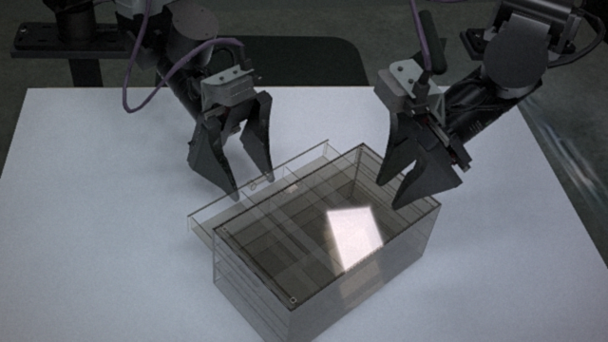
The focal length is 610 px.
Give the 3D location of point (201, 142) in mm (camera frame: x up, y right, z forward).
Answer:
(35, -127, 761)

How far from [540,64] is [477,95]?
89mm

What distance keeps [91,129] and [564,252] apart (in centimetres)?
69.4

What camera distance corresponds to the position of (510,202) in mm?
886

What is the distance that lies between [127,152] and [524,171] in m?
0.593

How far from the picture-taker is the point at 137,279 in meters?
0.737

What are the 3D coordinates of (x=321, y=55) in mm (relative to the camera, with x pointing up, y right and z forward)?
(282, 43, 1501)

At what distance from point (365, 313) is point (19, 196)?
1.560ft

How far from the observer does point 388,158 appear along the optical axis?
69.9 centimetres

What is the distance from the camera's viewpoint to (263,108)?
0.790 m

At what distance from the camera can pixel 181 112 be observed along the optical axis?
0.957 metres

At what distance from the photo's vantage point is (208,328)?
0.701 metres

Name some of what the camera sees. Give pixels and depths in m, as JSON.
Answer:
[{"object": "smoky clear drawer box", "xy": [282, 269], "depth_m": 0.641}]

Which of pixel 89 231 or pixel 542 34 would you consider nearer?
pixel 542 34

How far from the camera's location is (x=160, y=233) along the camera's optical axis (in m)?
0.789

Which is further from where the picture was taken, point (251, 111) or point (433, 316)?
point (251, 111)

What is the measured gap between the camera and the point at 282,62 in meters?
1.467

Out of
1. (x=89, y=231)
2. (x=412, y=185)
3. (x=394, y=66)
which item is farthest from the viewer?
(x=89, y=231)
